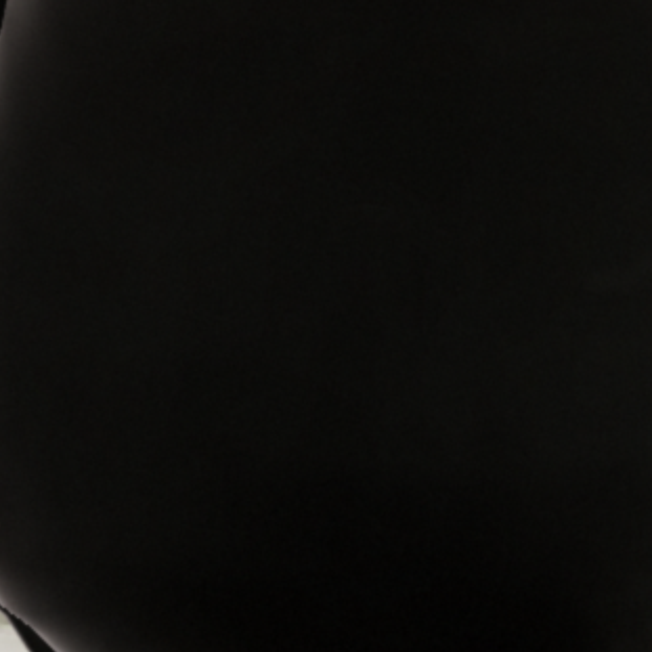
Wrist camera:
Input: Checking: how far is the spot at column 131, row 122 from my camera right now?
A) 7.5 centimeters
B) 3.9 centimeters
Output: A
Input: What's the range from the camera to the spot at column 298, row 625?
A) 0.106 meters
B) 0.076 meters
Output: B
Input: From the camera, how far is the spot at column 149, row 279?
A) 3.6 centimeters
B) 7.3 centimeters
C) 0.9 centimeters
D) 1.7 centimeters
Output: B
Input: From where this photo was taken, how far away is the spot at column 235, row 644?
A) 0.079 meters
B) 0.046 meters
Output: A
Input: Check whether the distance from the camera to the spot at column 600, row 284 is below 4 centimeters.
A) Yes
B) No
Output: B
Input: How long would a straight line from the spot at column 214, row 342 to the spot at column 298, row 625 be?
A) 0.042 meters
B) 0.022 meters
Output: B
